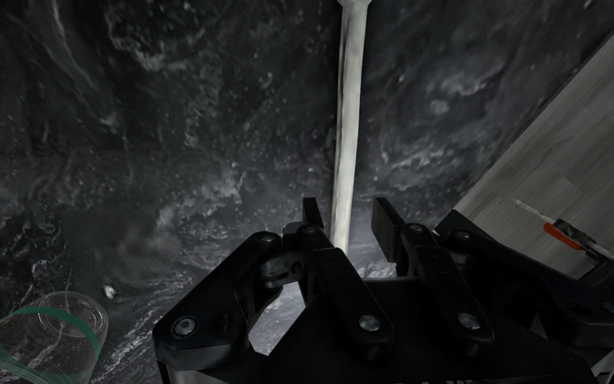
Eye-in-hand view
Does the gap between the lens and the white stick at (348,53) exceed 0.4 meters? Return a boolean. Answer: False
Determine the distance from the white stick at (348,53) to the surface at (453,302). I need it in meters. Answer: Around 0.132 meters.
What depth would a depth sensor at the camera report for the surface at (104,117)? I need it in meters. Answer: Around 0.174 meters.
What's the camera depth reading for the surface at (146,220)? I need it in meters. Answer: Maybe 0.200 meters.
